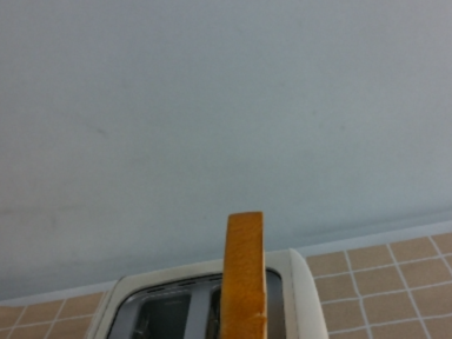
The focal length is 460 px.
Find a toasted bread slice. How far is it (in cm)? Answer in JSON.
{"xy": [251, 316], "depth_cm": 16.6}
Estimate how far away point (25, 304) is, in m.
0.553
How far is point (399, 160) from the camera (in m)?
0.501
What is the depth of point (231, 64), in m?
0.450
